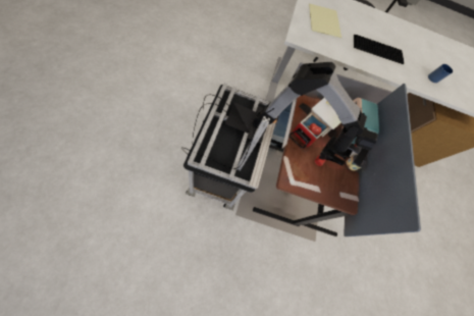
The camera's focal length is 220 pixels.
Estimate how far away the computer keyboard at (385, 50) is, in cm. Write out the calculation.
True span: about 35.7 cm
Endpoints: (353, 40), (403, 57)
Span in pixels = sqrt((403 - 353)^2 + (57 - 40)^2) = 53 px
Distance = focal length * true span / span in pixels = 220 * 35.7 / 53 = 148.2 cm
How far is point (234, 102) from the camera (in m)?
1.159
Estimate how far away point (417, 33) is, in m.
1.659
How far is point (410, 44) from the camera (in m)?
1.573
